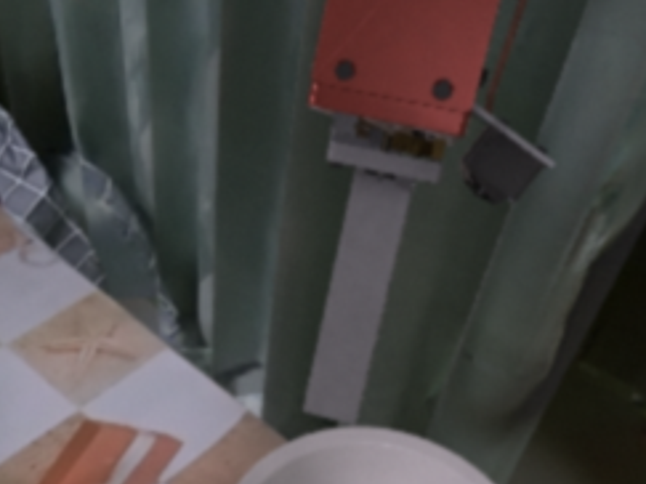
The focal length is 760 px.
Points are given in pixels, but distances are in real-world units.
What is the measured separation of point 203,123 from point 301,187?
0.743ft

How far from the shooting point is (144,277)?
1.185 meters

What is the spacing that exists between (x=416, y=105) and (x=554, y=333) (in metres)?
0.529

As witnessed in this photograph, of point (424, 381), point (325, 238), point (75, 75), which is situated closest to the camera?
point (325, 238)

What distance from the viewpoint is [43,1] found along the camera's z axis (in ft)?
3.308

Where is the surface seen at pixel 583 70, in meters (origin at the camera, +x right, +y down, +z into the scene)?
(0.170, -0.110, 0.530)

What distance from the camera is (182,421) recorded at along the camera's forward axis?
39.5 cm

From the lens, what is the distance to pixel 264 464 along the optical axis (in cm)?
32.9

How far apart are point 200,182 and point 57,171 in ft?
1.051

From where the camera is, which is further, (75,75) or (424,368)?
(75,75)

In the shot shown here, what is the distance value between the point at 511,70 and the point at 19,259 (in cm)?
39.1

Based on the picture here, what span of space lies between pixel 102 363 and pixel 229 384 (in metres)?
0.657

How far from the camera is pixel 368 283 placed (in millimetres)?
275

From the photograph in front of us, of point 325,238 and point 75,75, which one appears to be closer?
point 325,238

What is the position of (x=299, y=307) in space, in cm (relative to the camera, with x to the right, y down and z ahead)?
(-2.9, 7.5, 84.9)

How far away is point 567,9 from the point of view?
603mm

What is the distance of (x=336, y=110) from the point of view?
20.7 cm

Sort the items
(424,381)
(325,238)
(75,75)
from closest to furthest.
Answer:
(325,238) → (424,381) → (75,75)

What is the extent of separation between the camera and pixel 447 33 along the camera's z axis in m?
0.201

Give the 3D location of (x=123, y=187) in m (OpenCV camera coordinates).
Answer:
(-0.282, -0.074, 1.076)

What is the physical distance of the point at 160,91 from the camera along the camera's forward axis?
883 millimetres

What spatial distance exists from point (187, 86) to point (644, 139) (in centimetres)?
50.9
